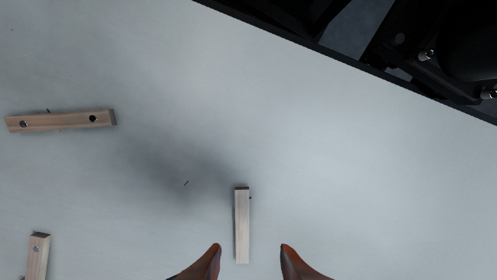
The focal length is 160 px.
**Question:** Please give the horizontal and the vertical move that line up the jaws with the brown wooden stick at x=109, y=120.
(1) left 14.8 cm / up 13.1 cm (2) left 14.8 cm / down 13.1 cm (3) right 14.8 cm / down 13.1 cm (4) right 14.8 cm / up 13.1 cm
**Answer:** 1

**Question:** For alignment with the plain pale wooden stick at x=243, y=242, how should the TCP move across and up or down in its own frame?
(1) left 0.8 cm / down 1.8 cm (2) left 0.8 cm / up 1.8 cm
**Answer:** 1

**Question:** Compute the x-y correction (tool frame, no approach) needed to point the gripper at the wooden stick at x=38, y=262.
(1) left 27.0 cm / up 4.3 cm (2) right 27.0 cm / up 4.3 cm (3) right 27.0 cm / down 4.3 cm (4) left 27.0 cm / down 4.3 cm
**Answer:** 4

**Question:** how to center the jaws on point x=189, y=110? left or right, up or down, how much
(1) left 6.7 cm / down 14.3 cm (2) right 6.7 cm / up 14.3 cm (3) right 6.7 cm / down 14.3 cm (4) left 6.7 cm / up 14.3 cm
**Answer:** 4

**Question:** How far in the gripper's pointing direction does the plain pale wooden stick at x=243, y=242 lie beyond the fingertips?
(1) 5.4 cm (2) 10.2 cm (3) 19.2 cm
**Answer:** 1

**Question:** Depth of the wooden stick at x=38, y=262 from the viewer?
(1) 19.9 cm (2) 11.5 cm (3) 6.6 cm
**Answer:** 1

